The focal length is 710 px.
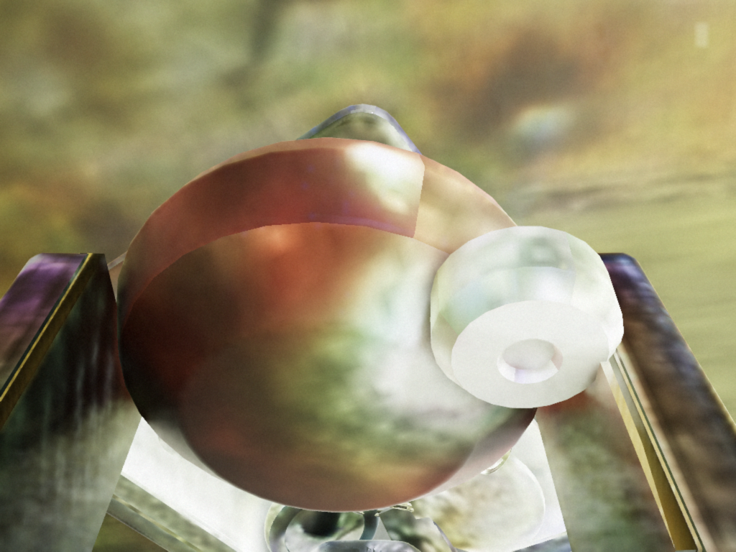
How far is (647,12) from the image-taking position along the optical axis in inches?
5.49

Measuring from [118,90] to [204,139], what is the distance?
0.81 inches

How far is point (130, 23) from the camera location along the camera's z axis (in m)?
0.14

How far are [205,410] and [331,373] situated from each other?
1.3 cm

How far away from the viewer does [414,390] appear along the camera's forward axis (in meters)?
0.06

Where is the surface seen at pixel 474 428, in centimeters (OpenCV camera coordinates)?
(1.0, 1.4, 6.6)

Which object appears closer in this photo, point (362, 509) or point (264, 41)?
point (362, 509)

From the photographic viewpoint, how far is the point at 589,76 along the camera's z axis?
14.8 cm

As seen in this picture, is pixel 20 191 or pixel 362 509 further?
pixel 20 191

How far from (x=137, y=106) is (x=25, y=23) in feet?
0.09

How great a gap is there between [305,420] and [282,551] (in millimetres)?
178

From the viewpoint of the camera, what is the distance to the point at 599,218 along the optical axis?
0.17 m

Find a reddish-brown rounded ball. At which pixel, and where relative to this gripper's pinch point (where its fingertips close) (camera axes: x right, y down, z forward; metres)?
(297, 359), offset (-0.003, 0.003, -0.017)

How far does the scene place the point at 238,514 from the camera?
22.6 centimetres

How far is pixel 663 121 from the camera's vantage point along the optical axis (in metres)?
0.15

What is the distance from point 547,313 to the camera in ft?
0.17

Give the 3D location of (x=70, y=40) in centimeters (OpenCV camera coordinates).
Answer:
(-6.2, -4.9, 14.7)

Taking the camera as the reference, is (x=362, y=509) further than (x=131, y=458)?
No
